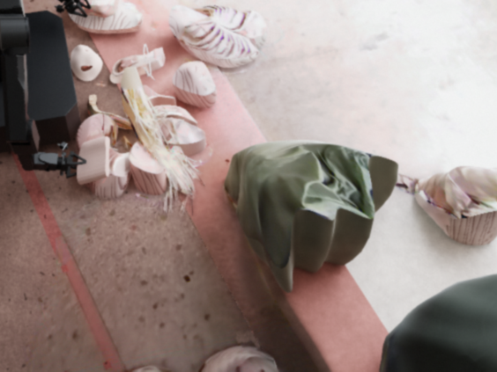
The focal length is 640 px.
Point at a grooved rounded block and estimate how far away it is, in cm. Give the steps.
Position in the image: (202, 95)
Edge pixels: (184, 63), (202, 107)
Apparent size = sqrt((202 - 184)**2 + (107 - 63)**2) = 48 px
Actual size ~ 23.0 cm
Distance from the camera = focal length * actual size / apparent size = 640 * 23.0 / 48 = 306.7 cm
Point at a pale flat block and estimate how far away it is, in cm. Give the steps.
Position in the image: (100, 163)
Edge pixels: (92, 181), (93, 139)
Apparent size = sqrt((93 - 92)**2 + (181 - 139)**2) = 42 px
Actual size ~ 18.6 cm
Distance from the camera = focal length * actual size / apparent size = 640 * 18.6 / 42 = 283.4 cm
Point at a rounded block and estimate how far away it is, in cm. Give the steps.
Position in the image: (156, 179)
Edge pixels: (144, 147), (152, 195)
Apparent size = sqrt((152 - 144)**2 + (195 - 147)**2) = 49 px
Actual size ~ 21.3 cm
Distance from the camera = focal length * actual size / apparent size = 640 * 21.3 / 49 = 278.2 cm
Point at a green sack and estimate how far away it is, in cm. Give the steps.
Position in the image: (334, 183)
Edge pixels: (244, 232), (388, 159)
Apparent size = sqrt((388 - 244)**2 + (232 - 159)**2) = 161 px
Actual size ~ 63.4 cm
Distance from the camera = focal length * actual size / apparent size = 640 * 63.4 / 161 = 252.0 cm
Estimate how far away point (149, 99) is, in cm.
284.4
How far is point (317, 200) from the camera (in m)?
2.319
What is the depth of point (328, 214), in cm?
228.0
